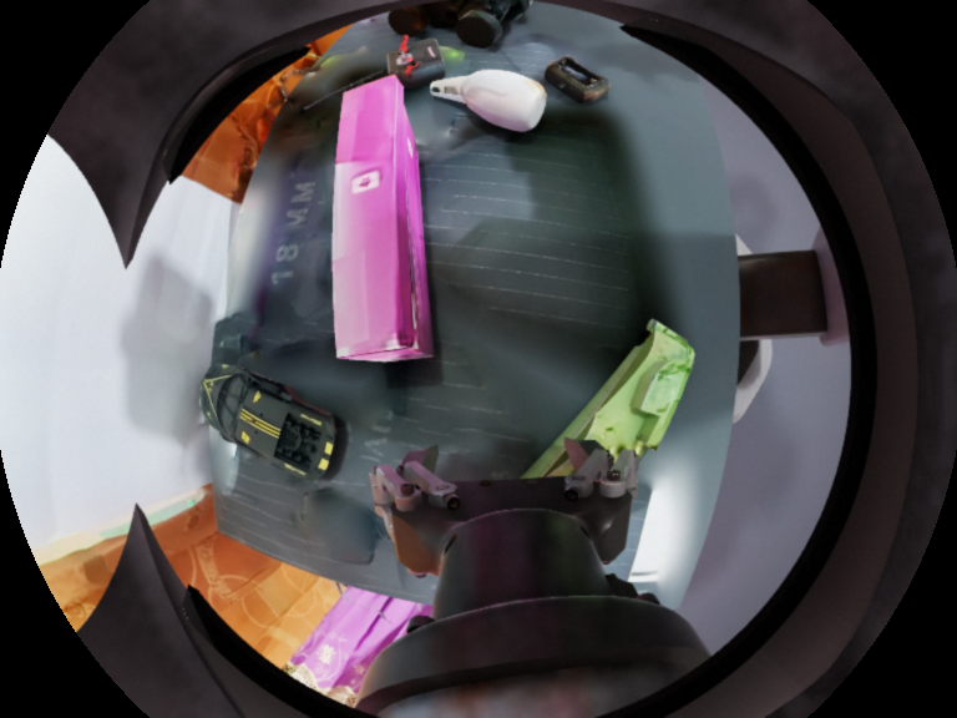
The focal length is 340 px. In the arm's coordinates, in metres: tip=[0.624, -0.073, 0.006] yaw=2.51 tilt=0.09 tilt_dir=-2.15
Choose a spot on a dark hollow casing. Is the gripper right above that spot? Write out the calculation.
Dark hollow casing: at (582, 81)
Spot straight below the gripper: (497, 422)
Error right in the image ≈ 0.143 m
Error up in the image ≈ 0.417 m
Image right, in the arm's axes = (cos(yaw), sin(yaw)) = (cos(2.51), sin(2.51)) = (-0.807, 0.590)
Image up, in the arm's axes = (-sin(yaw), cos(yaw)) = (-0.590, -0.807)
Move = error right · image right + error up · image up = 0.143 · (-0.807, 0.590) + 0.417 · (-0.590, -0.807) = (-0.361, -0.252) m
Goal = tip + move = (0.624, -0.073) + (-0.361, -0.252) = (0.263, -0.325) m
Distance to move = √((-0.361)² + (-0.252)²) = 0.440 m
Lined up (within 0.02 m)? 0.440 ≥ 0.02, so no
